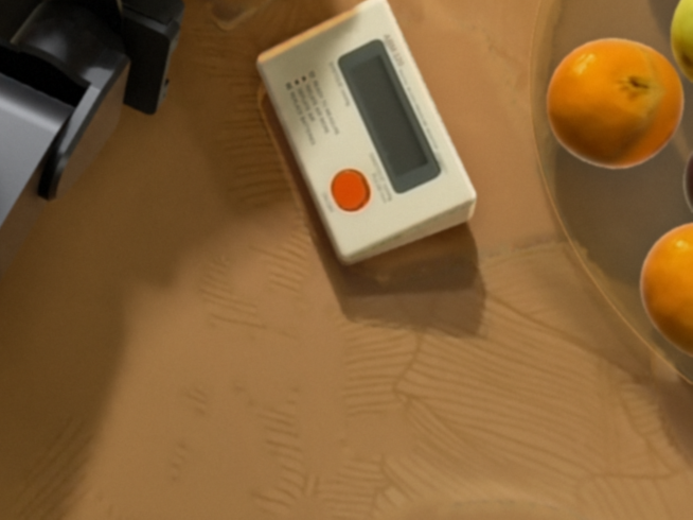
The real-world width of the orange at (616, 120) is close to 7.0cm.
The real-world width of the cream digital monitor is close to 8.3cm.
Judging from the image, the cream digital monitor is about 12.8cm long.
